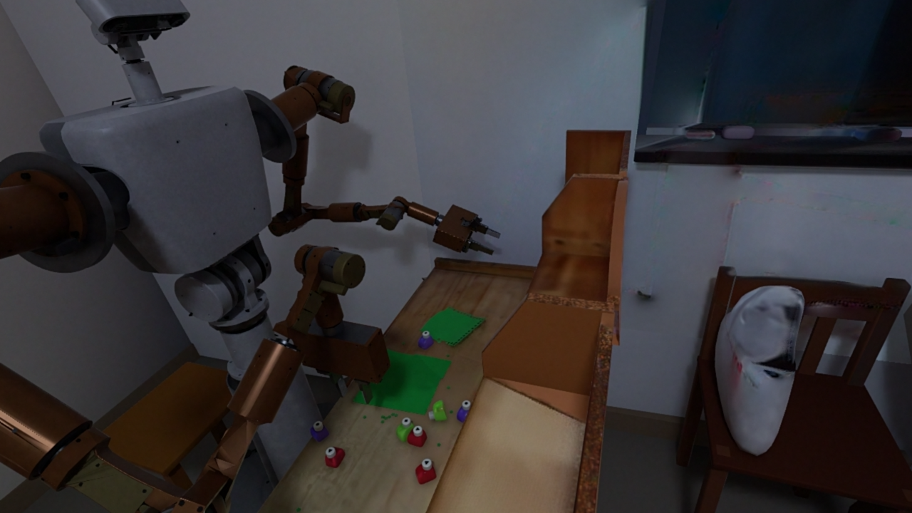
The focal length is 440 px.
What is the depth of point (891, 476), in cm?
94.1
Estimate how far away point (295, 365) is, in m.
0.58
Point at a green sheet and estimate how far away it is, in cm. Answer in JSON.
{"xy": [452, 329], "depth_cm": 105.3}
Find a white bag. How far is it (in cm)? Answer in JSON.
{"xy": [753, 343], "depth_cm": 98.5}
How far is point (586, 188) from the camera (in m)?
0.73
